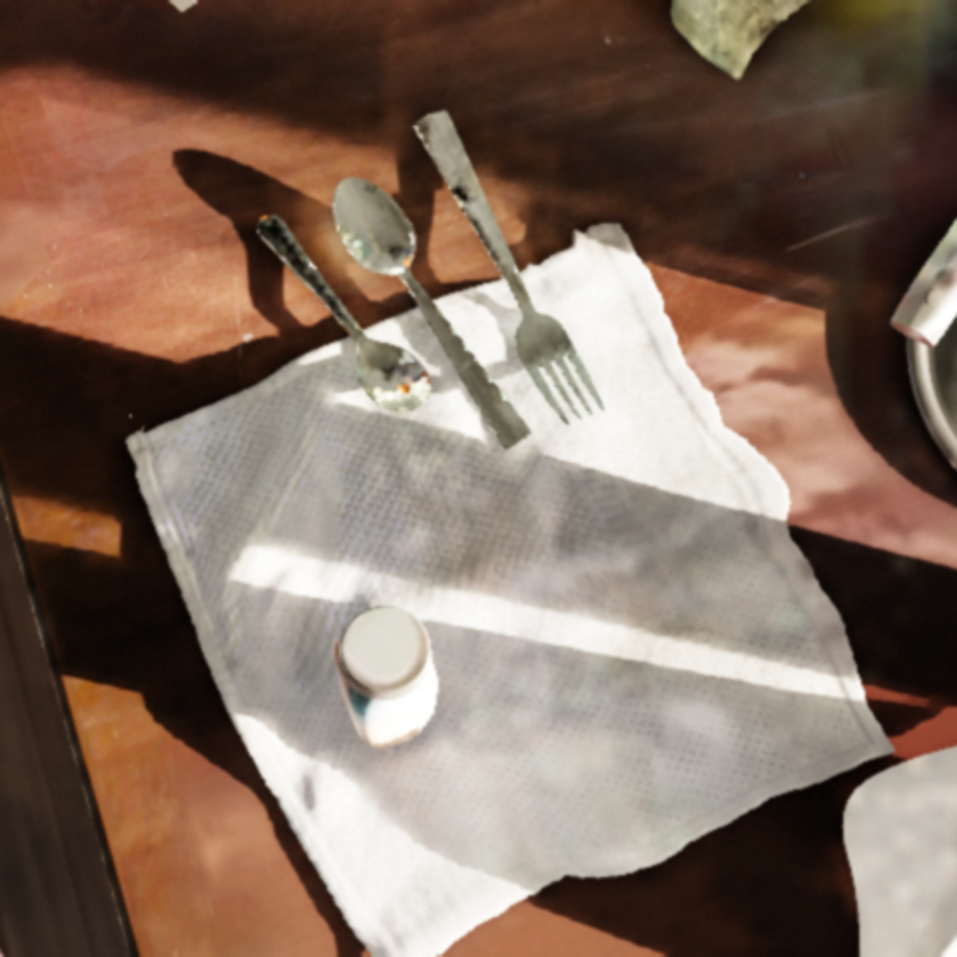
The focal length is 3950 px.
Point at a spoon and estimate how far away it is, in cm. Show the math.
Pixel: (365, 208)
Edges: (342, 181), (516, 442)
Apparent size = √((516 - 342)² + (442 - 181)²) = 314 px
Real size ≈ 16.0 cm
Depth = focal length × real size / apparent size = 3950 × 16.0 / 314 = 201.3 cm
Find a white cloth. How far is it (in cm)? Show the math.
Pixel: (680, 585)
Edges: (380, 323), (632, 870)
Apparent size = √((632 - 380)² + (870 - 323)²) = 602 px
Real size ≈ 30.1 cm
Depth = focal length × real size / apparent size = 3950 × 30.1 / 602 = 197.5 cm
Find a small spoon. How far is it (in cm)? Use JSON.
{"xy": [389, 383], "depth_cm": 194.4}
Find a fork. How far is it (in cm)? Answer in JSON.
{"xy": [539, 349], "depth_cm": 195.0}
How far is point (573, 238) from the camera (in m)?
1.969
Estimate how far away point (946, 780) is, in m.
1.840
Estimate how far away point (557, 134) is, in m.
1.992
